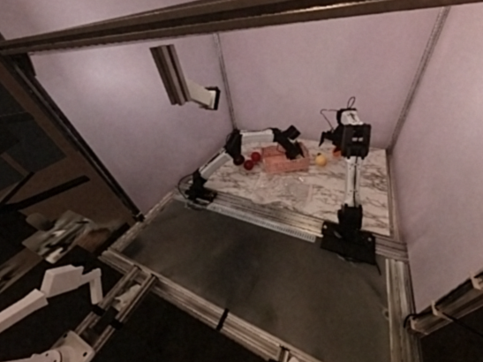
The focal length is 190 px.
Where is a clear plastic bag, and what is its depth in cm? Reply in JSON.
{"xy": [300, 195], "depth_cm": 103.0}
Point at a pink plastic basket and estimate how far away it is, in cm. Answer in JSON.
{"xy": [282, 160], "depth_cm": 128.9}
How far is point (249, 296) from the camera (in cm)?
68.8
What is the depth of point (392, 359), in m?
0.534
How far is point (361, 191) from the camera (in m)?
1.009
